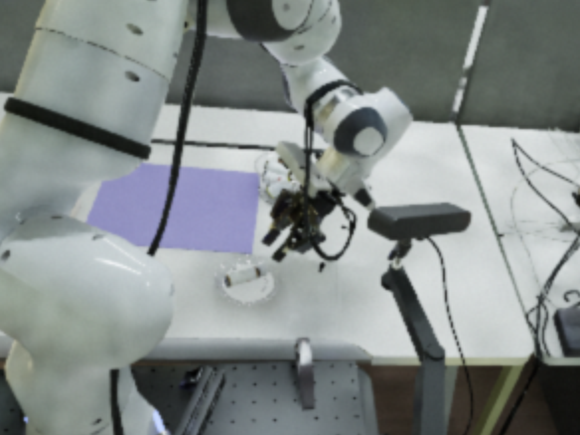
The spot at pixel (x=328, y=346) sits 1033 millimeters from the camera.
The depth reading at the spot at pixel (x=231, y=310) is 1081 millimeters.
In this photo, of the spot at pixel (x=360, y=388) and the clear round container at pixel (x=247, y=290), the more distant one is the clear round container at pixel (x=247, y=290).
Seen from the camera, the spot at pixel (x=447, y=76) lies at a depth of 1546 millimeters.
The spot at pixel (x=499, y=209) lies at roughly 1340 millimeters from the camera.
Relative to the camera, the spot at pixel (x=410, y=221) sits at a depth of 691 millimeters.
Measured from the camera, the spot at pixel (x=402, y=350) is 1028 millimeters away.
